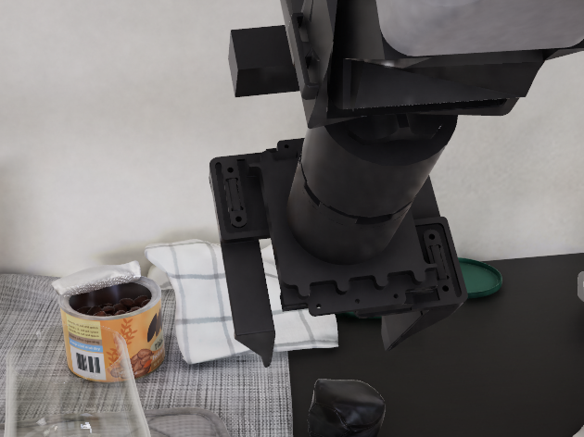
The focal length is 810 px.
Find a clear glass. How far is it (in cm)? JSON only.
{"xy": [69, 391], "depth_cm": 44.8}
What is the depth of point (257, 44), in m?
0.417
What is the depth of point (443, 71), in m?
0.273
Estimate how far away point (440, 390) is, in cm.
64.6
